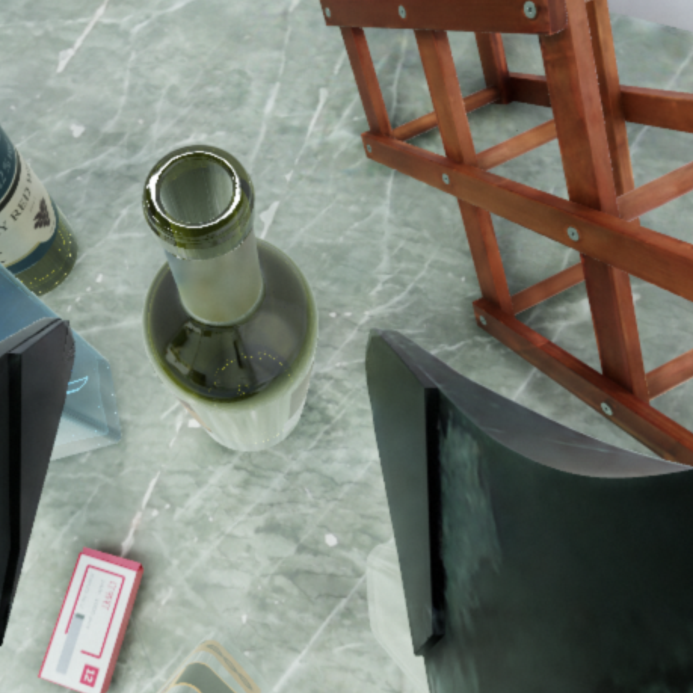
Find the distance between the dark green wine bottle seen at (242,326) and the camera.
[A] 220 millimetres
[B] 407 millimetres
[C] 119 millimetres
A
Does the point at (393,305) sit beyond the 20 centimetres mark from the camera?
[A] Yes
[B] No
A
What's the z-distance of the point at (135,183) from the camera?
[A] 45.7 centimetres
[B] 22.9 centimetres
A
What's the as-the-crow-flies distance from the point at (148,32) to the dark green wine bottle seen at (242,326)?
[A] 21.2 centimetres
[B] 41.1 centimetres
B
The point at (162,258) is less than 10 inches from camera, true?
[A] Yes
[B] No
B
